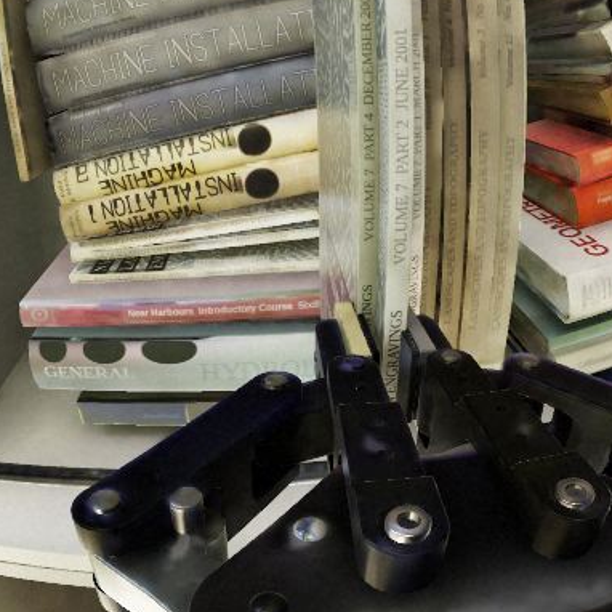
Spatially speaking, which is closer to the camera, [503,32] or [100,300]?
[503,32]

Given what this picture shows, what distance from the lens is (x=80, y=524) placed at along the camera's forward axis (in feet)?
0.239

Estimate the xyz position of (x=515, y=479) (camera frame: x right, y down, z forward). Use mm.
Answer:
(33, 28, 76)

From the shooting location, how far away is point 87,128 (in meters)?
0.328

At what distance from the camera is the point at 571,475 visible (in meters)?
0.072

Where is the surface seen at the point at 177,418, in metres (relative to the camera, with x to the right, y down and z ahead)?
(-0.091, 0.084, 0.370)

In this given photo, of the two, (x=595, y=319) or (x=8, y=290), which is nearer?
(x=595, y=319)

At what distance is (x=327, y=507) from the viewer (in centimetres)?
8.2

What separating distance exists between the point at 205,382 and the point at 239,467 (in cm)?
25.0

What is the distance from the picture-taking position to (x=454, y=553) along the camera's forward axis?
71 millimetres

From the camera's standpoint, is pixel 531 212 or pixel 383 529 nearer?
pixel 383 529

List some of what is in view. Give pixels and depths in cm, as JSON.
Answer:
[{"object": "grey volume", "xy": [257, 32], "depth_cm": 30.6}, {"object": "thin journal", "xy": [354, 151], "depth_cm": 14.0}]

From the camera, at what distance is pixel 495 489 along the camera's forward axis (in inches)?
3.28

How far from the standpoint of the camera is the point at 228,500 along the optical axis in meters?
0.099

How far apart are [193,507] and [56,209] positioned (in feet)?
1.718

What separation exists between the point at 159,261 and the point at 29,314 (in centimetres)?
10.3

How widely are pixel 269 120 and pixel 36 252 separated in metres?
0.331

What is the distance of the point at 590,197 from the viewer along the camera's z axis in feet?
1.261
